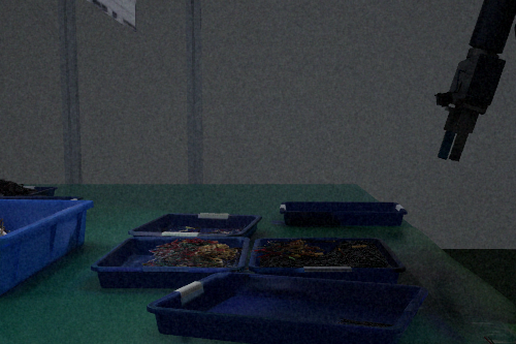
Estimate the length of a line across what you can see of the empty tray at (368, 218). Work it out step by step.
Actual size: about 21.6 cm
Opposite edges: (279, 213), (407, 213)
Apparent size = 407 - 279 = 128 px
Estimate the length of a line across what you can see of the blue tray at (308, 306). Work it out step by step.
Actual size: about 22.0 cm
Opposite edges: (149, 303), (410, 322)
Apparent size = sqrt((410 - 149)^2 + (322 - 303)^2) = 262 px
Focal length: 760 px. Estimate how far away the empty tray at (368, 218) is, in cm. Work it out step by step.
Depth = focal length * actual size / apparent size = 760 * 21.6 / 128 = 128.2 cm
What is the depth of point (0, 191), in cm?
163.9
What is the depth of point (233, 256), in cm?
96.5
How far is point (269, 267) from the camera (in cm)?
81.9
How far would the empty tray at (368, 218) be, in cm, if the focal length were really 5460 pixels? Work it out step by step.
Depth = focal length * actual size / apparent size = 5460 * 21.6 / 128 = 921.4 cm
